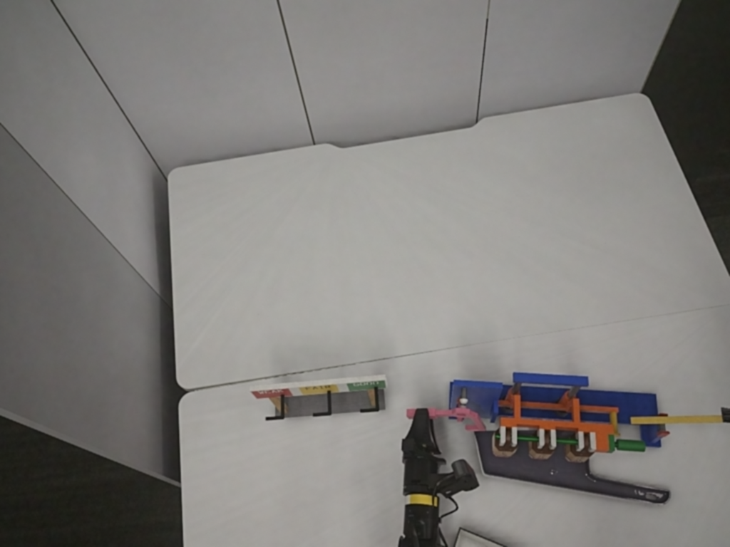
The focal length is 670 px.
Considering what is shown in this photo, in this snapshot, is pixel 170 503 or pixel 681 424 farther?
pixel 170 503

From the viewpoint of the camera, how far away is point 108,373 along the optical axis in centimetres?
118.2

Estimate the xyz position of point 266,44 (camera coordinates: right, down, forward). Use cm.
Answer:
(-20.3, -47.4, 138.8)

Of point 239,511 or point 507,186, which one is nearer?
point 239,511

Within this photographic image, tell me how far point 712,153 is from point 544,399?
1.294 meters

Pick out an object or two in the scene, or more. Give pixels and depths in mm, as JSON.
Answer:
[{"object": "container", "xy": [569, 451], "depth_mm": 1167}, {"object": "board", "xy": [351, 399], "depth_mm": 1350}, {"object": "yellow bar", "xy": [635, 421], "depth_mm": 1194}, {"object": "pink angled bar", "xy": [455, 412], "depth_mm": 1147}]

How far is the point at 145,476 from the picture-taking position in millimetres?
2072

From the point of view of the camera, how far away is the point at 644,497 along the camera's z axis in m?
1.226

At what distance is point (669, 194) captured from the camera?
4.913ft

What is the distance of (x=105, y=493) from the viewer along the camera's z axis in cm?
206.0

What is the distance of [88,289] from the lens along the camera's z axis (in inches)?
45.58

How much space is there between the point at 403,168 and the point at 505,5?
1.375 feet

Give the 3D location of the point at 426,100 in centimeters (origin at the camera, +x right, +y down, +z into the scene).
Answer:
(14.7, -41.2, 160.0)

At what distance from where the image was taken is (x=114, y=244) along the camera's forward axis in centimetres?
131.0

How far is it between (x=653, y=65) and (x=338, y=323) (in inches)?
38.21

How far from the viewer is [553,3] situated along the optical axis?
54.31 inches

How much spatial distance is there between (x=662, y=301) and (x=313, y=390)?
2.453 ft

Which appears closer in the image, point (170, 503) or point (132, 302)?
point (132, 302)
